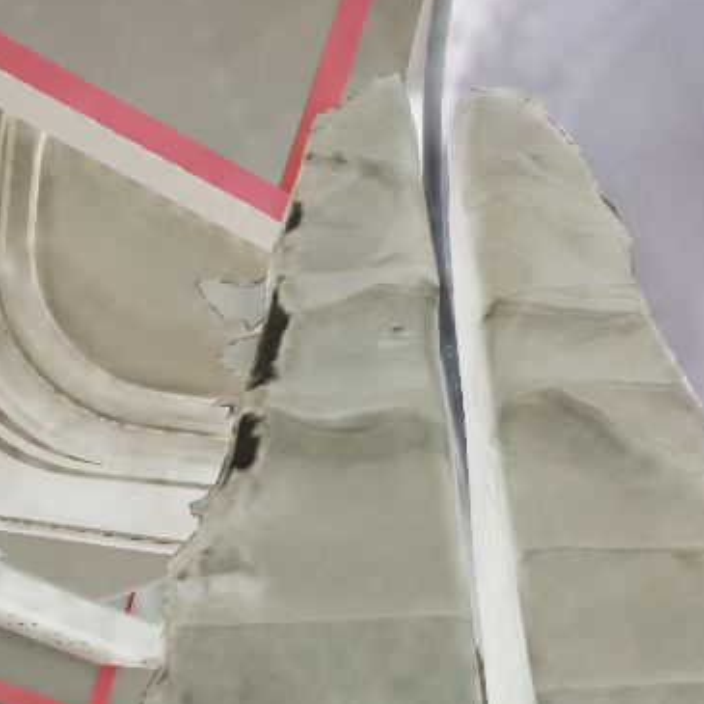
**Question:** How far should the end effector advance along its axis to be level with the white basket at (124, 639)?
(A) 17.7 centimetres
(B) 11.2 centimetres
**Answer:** (A)

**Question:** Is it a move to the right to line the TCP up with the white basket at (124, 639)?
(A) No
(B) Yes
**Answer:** (A)

